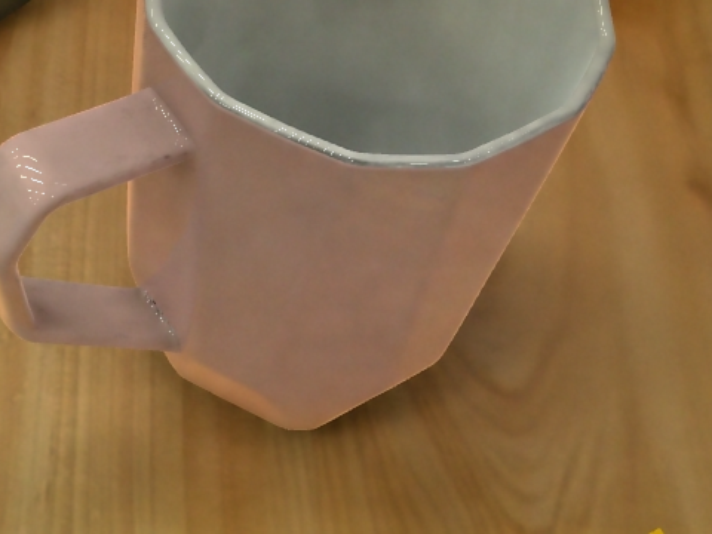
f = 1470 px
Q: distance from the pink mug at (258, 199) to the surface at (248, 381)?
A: 6.0 cm
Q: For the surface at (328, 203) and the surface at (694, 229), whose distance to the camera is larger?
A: the surface at (694, 229)
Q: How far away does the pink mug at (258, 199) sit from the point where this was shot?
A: 24.6 cm
